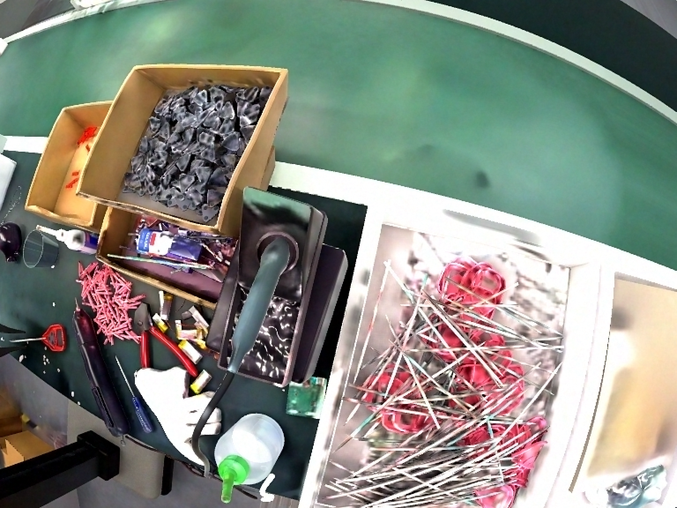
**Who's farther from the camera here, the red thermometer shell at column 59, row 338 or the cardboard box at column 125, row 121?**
The red thermometer shell is further away.

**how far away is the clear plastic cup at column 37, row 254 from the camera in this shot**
That's 41.3 cm.

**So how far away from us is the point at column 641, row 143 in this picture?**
Its depth is about 42.9 cm.

